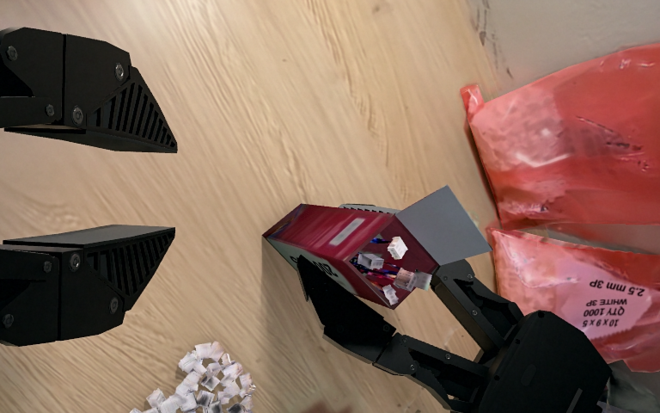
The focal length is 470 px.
what is distance of the spot at column 423, row 200 to the camera
Tell me briefly.
Answer: Its depth is about 9.5 inches.
what is distance of the wire connector located at column 397, row 248 to the camera
Tell me briefly.
Answer: Its depth is about 9.9 inches.
what is distance of the spot at column 528, row 145 to the camera
Tell me briefly.
Answer: Its depth is about 16.4 inches.
what is distance of the spot at column 440, row 240 to the camera
Tell me briefly.
Answer: Its depth is about 10.1 inches.
what is distance of the spot at column 582, row 298 to the camera
Tell me briefly.
Answer: Its depth is about 16.9 inches.
